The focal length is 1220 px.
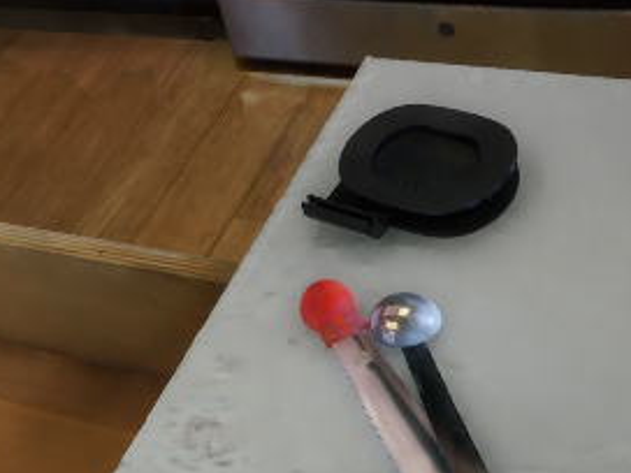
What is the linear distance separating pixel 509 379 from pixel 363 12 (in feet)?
5.006

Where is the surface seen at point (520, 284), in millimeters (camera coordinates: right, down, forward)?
(67, 16, 405)

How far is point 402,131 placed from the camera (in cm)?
45.1

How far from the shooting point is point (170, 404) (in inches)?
15.62

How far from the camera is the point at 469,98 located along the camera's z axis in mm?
479

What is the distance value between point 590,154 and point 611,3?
131.5 centimetres

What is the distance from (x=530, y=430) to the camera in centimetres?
36.3

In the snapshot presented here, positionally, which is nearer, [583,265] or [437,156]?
[583,265]

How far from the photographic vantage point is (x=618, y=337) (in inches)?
15.02

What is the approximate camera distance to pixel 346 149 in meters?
0.448

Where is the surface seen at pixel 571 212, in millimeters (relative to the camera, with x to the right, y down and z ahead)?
(87, -8, 424)

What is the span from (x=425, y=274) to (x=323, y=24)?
152.2cm

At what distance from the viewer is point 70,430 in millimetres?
600

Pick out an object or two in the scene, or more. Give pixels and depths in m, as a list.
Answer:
- small steel measuring spoon (469, 471): 0.346 m
- black rounded holder (409, 186): 0.427 m

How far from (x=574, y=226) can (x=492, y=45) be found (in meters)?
1.431

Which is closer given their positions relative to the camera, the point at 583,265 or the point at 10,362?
the point at 583,265

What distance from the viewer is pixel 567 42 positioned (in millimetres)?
1763

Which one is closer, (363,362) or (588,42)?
(363,362)
